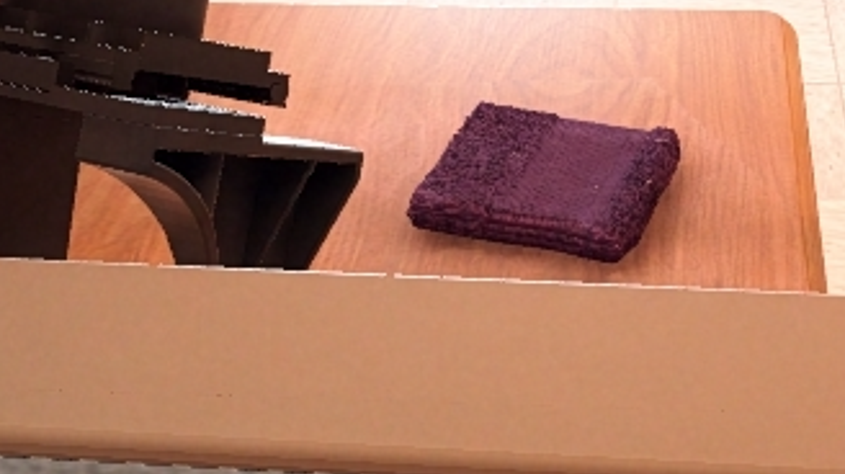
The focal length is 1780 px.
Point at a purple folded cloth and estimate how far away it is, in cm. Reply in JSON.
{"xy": [511, 148], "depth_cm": 82.7}
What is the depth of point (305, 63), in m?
0.957
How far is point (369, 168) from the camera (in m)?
0.848
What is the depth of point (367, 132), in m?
0.882
